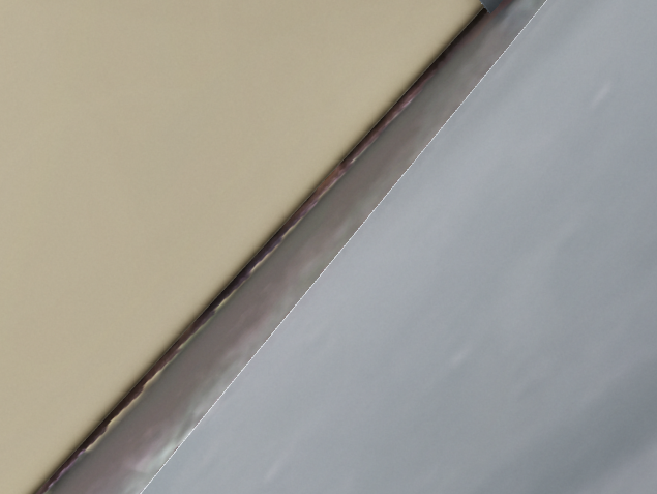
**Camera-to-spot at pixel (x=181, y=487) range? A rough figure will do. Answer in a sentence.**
Relative to the camera, the spot at pixel (x=181, y=487) sits at a depth of 53 cm.

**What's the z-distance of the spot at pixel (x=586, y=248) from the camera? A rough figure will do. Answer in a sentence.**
The picture puts the spot at pixel (x=586, y=248) at a depth of 48 cm.

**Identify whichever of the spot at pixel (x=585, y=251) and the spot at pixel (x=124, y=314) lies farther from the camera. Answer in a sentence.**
Between the spot at pixel (x=124, y=314) and the spot at pixel (x=585, y=251), the one that lies farther from the camera is the spot at pixel (x=124, y=314).

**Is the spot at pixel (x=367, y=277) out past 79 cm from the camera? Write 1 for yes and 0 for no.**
0

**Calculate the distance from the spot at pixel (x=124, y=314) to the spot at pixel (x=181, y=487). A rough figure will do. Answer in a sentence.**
Going straight from the spot at pixel (x=124, y=314) to the spot at pixel (x=181, y=487) covers 6 cm.

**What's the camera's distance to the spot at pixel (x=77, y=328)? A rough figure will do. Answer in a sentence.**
By my estimate, the spot at pixel (x=77, y=328) is 58 cm from the camera.

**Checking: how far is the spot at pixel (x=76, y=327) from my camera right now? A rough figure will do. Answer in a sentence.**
The spot at pixel (x=76, y=327) has a depth from the camera of 58 cm.

